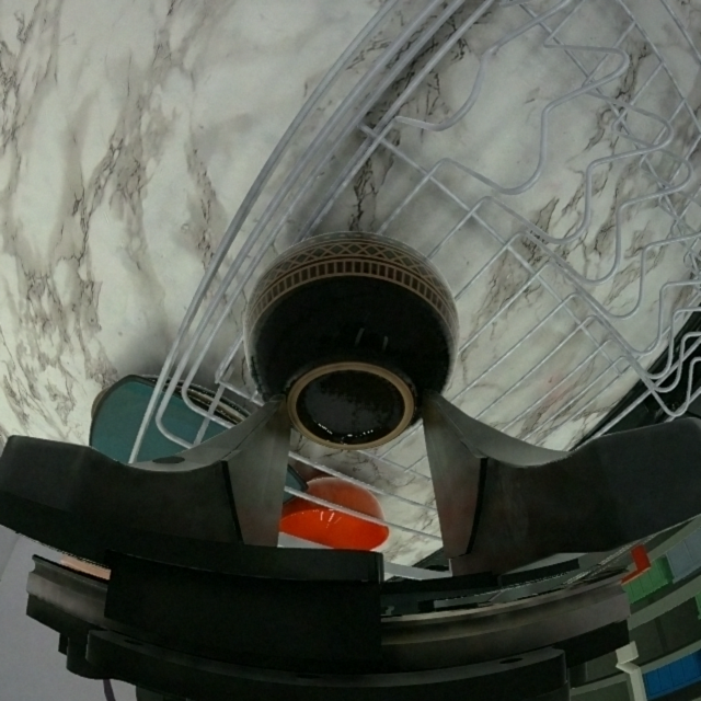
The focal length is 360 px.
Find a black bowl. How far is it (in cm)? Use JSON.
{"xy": [317, 315], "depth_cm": 13.5}
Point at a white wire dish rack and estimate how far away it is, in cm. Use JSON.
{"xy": [287, 211], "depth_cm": 14.6}
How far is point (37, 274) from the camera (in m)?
0.216
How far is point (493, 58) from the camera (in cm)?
14.2
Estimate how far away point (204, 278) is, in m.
0.100
